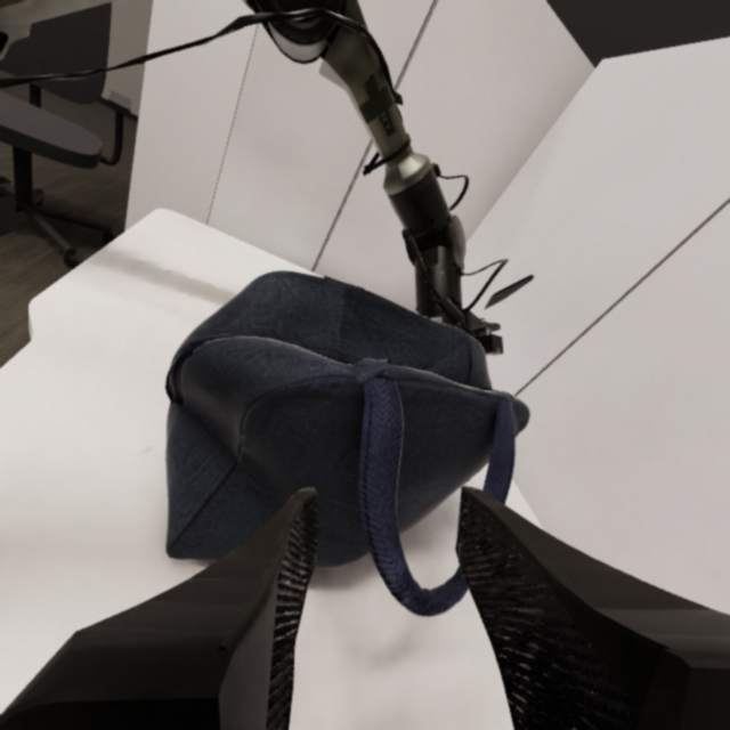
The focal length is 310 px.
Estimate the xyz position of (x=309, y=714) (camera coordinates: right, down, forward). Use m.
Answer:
(-0.031, 0.193, 0.169)

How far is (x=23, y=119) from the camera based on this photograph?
46.67 inches

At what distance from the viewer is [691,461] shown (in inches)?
12.47

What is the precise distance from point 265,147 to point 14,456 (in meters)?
0.792

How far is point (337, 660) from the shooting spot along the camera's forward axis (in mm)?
193

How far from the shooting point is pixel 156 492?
0.214 metres

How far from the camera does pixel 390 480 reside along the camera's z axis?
0.132 m

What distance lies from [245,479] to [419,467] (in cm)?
10.2

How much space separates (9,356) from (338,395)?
1.392m

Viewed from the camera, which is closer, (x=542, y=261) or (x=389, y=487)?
(x=389, y=487)

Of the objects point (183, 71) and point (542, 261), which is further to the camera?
point (183, 71)

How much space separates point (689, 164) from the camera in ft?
1.312

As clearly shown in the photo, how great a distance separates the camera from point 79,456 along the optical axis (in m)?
0.207

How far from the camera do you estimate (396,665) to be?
20.7 centimetres

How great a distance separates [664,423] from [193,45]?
553 mm

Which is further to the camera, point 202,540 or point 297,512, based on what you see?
point 202,540

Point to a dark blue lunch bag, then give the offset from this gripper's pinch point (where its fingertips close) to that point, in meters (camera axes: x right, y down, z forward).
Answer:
(364, 399), offset (-0.008, -0.035, 0.036)

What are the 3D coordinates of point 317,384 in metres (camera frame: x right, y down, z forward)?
(-0.019, 0.008, 0.123)
